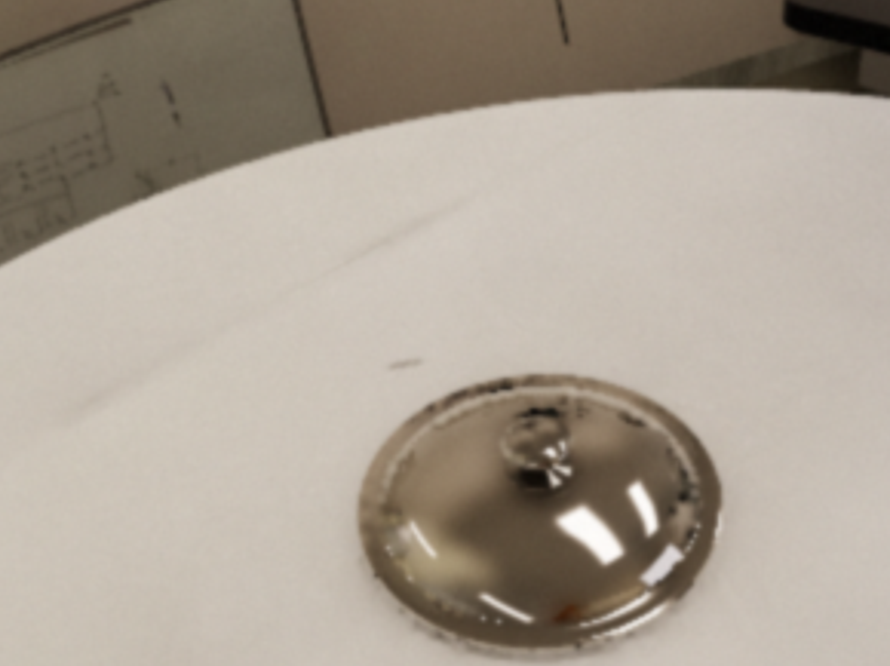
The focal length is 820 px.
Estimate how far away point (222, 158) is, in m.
1.581
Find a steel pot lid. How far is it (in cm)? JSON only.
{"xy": [538, 569], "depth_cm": 18.1}
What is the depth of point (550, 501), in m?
0.194
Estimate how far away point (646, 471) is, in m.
0.203
